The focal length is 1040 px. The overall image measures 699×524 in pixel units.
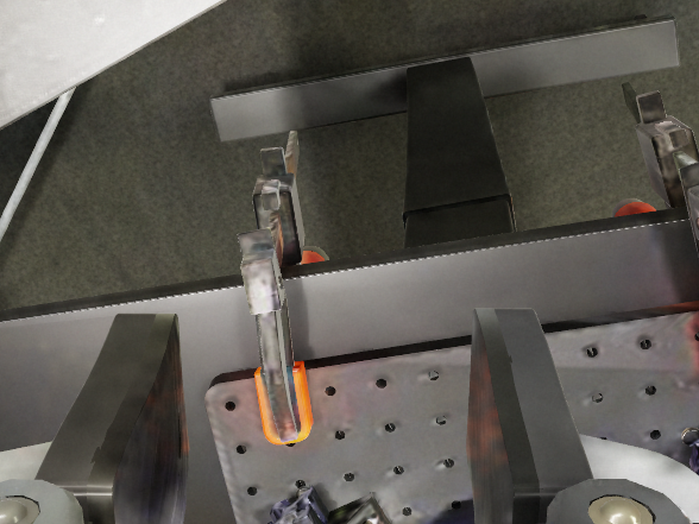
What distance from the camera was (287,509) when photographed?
525 mm

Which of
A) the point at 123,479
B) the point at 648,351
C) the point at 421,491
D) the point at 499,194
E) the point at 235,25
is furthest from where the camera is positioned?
the point at 235,25

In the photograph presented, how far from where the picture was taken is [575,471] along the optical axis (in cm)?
9.5

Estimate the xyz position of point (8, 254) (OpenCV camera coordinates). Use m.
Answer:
(-0.512, -0.011, 1.565)

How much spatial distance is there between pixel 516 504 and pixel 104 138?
1.458m

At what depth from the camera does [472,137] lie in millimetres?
979

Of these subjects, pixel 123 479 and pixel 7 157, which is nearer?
pixel 123 479

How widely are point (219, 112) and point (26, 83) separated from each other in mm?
912

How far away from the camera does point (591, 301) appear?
500mm

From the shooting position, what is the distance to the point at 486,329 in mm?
121

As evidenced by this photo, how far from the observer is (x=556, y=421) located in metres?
0.103

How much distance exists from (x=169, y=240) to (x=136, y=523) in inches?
57.58

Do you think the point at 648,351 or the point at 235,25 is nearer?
the point at 648,351

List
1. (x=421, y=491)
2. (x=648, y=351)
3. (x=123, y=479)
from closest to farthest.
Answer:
(x=123, y=479)
(x=648, y=351)
(x=421, y=491)

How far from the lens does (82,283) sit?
1.577m

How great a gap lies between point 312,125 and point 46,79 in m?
0.914

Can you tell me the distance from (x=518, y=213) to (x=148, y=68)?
0.566 m

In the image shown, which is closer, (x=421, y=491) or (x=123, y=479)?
(x=123, y=479)

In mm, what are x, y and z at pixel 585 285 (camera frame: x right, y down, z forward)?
(113, 11, 497)

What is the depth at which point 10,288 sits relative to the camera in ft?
5.202

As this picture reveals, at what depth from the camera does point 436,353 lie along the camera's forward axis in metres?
0.502

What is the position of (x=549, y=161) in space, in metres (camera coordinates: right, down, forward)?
(0.284, -0.143, 1.470)

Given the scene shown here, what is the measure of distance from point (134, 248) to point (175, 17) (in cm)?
112.8
